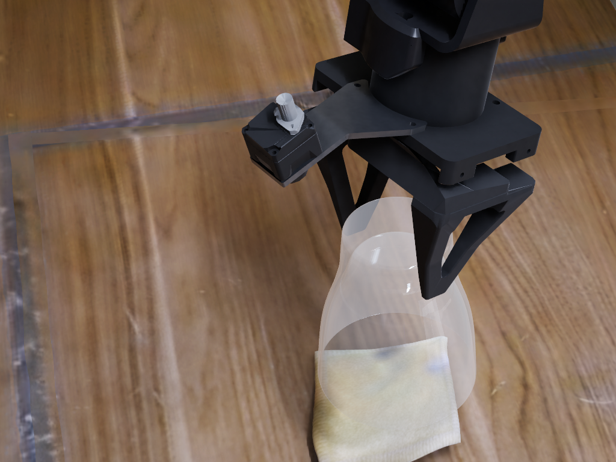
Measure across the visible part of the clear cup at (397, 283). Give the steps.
Real size ≈ 12.8 cm
Endpoints: (397, 196), (397, 430)
Apparent size = 430 − 196 = 234 px
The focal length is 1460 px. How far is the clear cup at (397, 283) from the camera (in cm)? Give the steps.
Distance = focal length × real size ÷ apparent size = 1460 × 12.8 ÷ 234 = 79.9 cm
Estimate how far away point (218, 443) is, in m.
0.863
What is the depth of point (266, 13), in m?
1.172
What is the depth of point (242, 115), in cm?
108.0
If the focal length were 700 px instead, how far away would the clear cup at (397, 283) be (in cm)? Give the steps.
Distance = focal length × real size ÷ apparent size = 700 × 12.8 ÷ 234 = 38.3 cm
